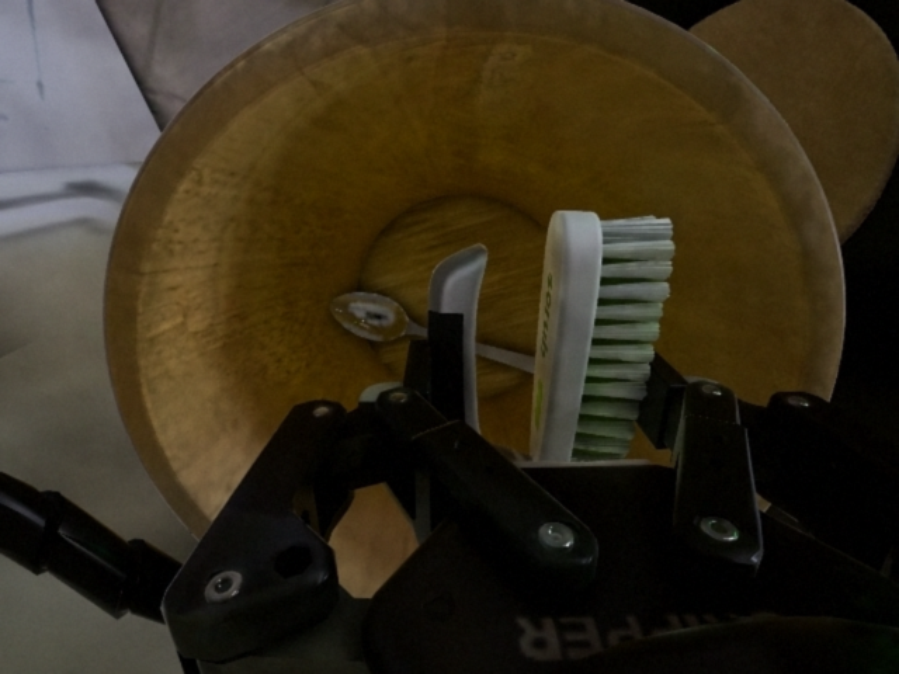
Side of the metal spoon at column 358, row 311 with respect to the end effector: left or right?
left
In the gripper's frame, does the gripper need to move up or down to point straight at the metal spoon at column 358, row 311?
down
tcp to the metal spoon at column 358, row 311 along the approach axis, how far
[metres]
about 0.150 metres
